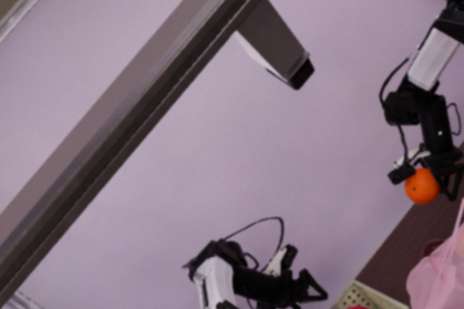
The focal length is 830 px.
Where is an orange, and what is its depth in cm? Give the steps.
Position in the image: (426, 193)
Endpoints: (413, 175), (430, 202)
Apparent size = sqrt((430 - 413)^2 + (202 - 175)^2) = 32 px
True size ≈ 6.5 cm
Distance from the camera = focal length * true size / apparent size = 830 * 6.5 / 32 = 168.6 cm
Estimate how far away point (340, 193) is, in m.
2.043
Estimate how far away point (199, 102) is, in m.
1.923
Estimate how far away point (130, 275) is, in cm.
191.4
